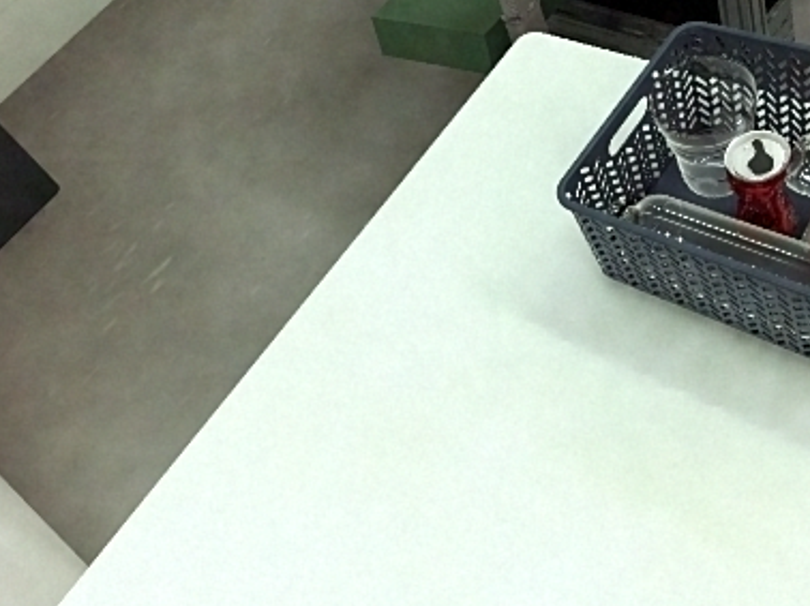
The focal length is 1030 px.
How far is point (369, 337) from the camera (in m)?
0.98
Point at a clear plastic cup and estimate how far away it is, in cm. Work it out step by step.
Location: (718, 88)
Edge pixels: (681, 171), (720, 55)
Apparent span = √((720 − 681)² + (171 − 55)²) = 122 px
Real span ≈ 10.6 cm
Depth = focal length × real span / apparent span = 1030 × 10.6 / 122 = 89.5 cm
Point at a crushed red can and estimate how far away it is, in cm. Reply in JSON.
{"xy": [761, 198], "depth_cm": 82.8}
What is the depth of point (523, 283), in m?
0.96
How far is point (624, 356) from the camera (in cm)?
87.6
